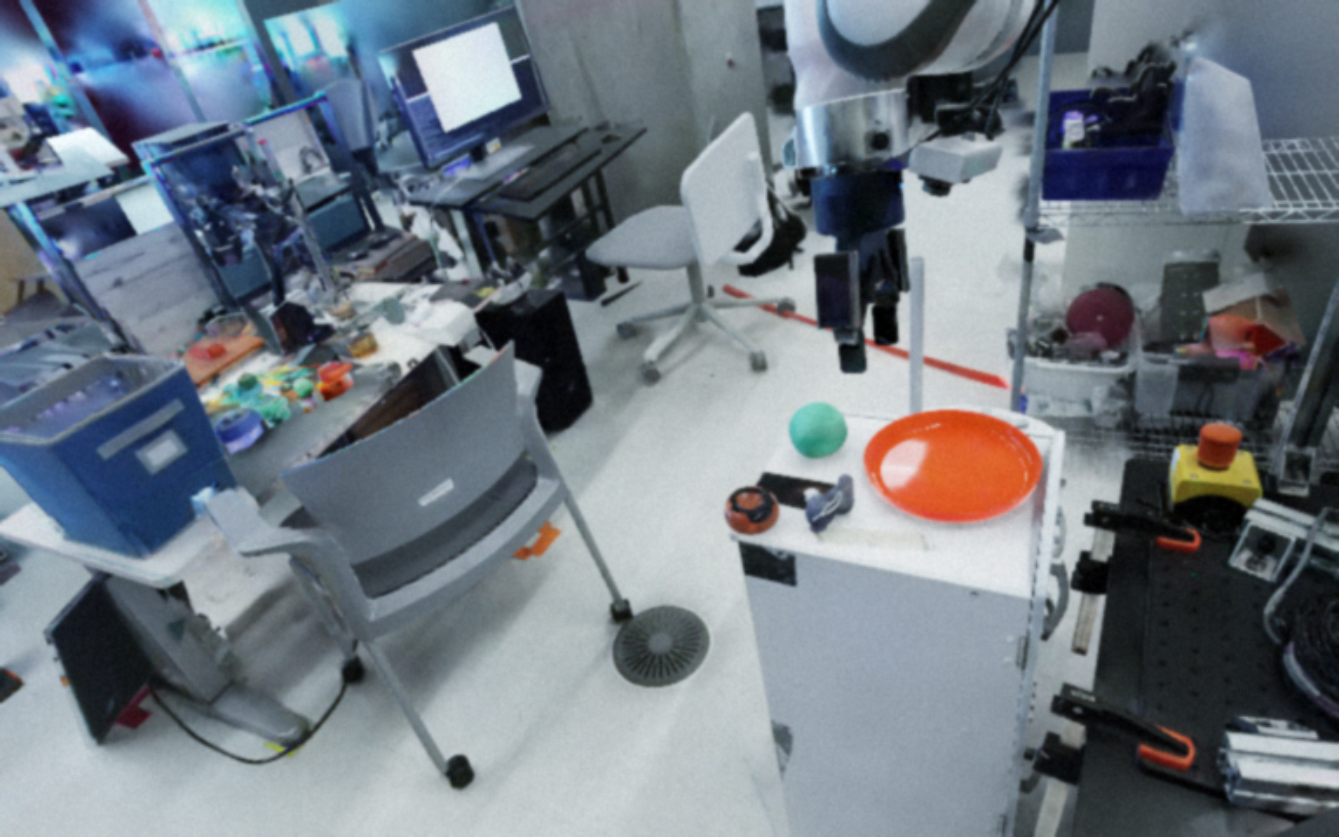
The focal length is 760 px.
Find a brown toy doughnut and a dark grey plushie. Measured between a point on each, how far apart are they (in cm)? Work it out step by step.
Brown toy doughnut: at (762, 511), depth ≈ 80.7 cm
Dark grey plushie: at (820, 511), depth ≈ 78.4 cm
Difference across the image ≈ 5.6 cm
Depth difference = 80.7 − 78.4 = 2.3 cm
Total distance = √(difference across the image² + depth difference²) = √(5.6² + 2.3²) = 6.1 cm
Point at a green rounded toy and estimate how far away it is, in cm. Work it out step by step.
Position in the image: (818, 429)
Edges: (805, 404), (830, 455)
Apparent span = √((830 − 805)² + (455 − 404)²) = 57 px
Physical span ≈ 6.6 cm
Depth = focal length × physical span / apparent span = 760 × 6.6 / 57 = 88.0 cm
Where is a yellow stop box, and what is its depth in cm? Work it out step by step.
Position in the image: (1212, 469)
Edges: (1209, 424), (1209, 522)
Apparent span = 522 − 424 = 98 px
Physical span ≈ 10.9 cm
Depth = focal length × physical span / apparent span = 760 × 10.9 / 98 = 84.5 cm
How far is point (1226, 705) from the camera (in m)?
0.676
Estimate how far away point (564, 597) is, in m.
1.934
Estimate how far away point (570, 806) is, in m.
1.474
